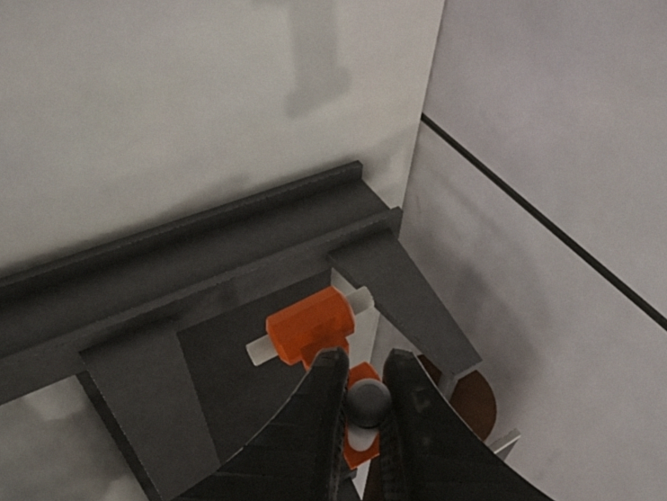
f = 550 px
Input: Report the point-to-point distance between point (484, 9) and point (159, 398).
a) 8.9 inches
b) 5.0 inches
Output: a
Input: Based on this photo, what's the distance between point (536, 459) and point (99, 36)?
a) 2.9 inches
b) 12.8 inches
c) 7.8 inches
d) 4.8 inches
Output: b
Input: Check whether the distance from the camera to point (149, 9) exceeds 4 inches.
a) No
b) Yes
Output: b
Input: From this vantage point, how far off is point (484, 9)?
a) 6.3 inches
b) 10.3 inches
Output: b
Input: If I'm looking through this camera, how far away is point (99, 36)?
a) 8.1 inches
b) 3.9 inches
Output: a
